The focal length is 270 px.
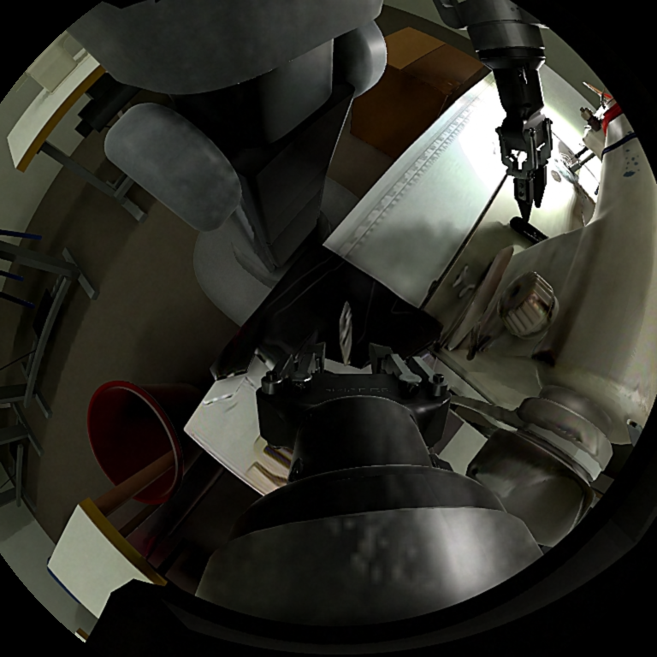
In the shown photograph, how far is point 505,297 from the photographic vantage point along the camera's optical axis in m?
0.16

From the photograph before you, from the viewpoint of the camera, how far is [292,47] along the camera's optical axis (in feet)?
0.28

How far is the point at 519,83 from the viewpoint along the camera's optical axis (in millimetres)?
133

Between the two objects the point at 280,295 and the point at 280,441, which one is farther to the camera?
the point at 280,295

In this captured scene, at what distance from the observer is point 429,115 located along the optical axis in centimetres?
69.4

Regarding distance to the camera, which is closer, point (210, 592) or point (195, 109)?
point (210, 592)

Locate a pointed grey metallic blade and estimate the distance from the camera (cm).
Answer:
(346,329), 25.5 cm

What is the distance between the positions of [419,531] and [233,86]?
0.702ft

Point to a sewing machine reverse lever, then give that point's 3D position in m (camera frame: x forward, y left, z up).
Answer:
(500,265), at (0.195, -0.144, 0.053)

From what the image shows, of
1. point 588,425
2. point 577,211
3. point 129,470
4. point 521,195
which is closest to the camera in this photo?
point 588,425

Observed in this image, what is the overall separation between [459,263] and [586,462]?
9.51 inches

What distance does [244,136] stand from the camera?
0.570ft

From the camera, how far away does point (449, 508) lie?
1.22 inches

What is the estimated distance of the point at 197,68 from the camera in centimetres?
7.4

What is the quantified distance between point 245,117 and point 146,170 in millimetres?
79

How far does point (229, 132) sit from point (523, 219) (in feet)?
1.06

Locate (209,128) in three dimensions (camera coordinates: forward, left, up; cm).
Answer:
(17.6, 10.3, 17.2)

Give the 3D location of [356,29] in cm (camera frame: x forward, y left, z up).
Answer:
(14.0, -2.5, 26.9)

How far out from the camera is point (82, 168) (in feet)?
2.20

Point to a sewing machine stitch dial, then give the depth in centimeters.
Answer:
(529, 303), 12.8 centimeters
